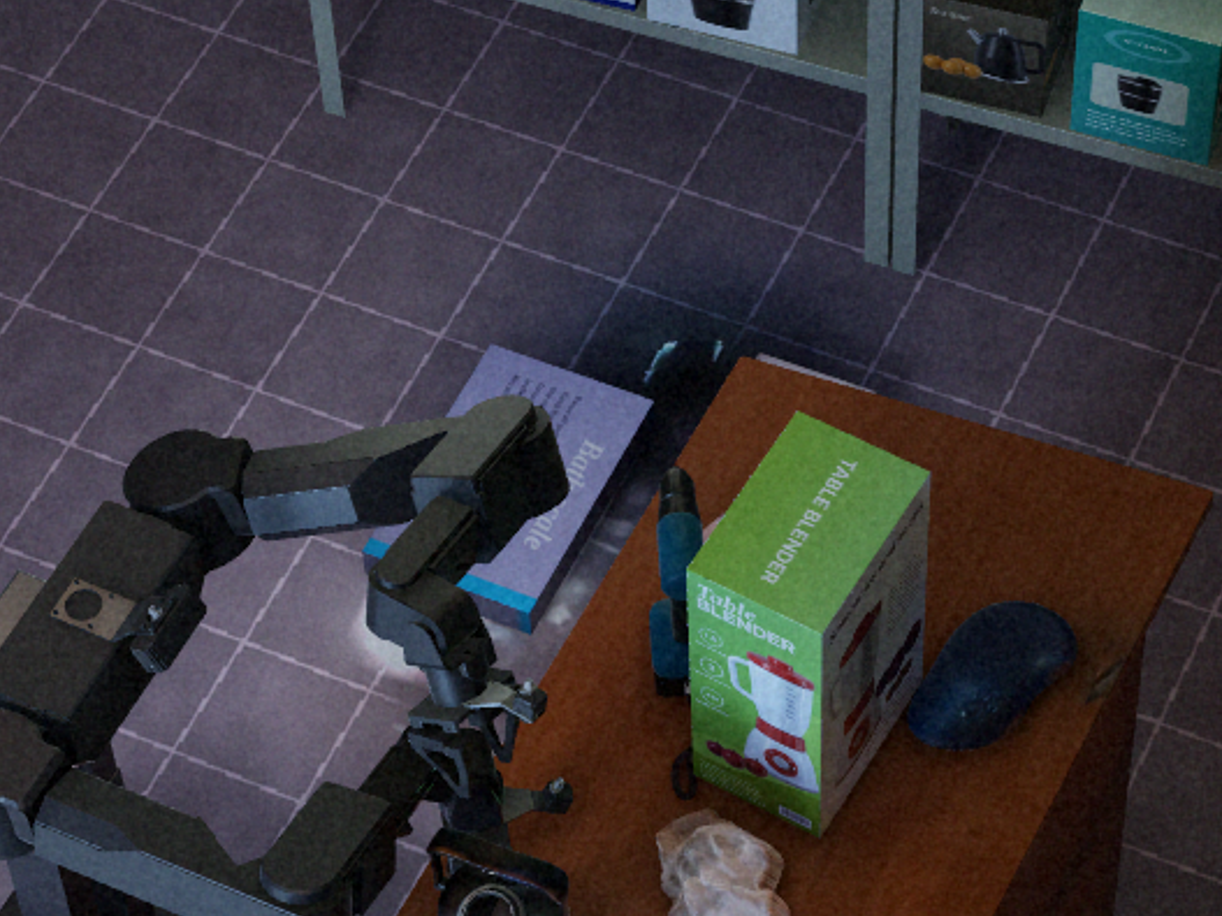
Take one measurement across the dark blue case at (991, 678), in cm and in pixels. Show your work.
Actual size ≈ 12.4 cm
Endpoints: (948, 639), (1026, 711)
Apparent size = sqrt((1026 - 948)^2 + (711 - 639)^2) = 106 px
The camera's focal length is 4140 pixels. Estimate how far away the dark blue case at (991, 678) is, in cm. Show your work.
Distance = focal length * actual size / apparent size = 4140 * 12.4 / 106 = 484.3 cm
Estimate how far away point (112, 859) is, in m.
4.129
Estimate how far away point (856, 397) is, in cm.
487.7
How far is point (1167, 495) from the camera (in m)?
4.765
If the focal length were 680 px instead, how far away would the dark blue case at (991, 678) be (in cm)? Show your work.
Distance = focal length * actual size / apparent size = 680 * 12.4 / 106 = 79.5 cm
